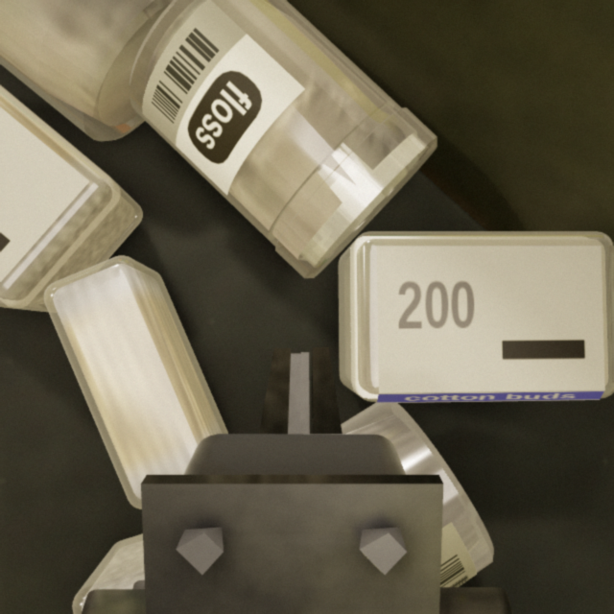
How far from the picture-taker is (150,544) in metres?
0.056

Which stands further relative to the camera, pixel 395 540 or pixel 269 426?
pixel 269 426

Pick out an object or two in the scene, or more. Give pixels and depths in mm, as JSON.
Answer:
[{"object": "clear tub", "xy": [250, 91], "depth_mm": 178}, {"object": "clear rectangular box", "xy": [144, 348], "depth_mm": 179}]

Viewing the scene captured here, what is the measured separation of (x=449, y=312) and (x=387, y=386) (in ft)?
0.091

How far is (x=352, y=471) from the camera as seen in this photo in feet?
0.203

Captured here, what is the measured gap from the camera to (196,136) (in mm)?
188

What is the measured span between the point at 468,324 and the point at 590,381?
0.039 metres

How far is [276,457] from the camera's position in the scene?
0.066m

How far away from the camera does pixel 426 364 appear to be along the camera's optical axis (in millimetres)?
177

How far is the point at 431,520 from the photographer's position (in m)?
0.056

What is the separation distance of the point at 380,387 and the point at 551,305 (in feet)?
0.181

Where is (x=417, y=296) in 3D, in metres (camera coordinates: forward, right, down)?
(0.178, 0.032, -0.003)

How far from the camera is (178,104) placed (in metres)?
0.185

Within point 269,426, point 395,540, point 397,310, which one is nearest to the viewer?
point 395,540

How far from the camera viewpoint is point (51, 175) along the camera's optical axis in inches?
7.04

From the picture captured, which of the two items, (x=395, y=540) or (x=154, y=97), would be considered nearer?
(x=395, y=540)

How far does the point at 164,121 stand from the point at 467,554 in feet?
0.514

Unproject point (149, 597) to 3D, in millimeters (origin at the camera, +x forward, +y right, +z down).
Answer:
(57, -14, 27)
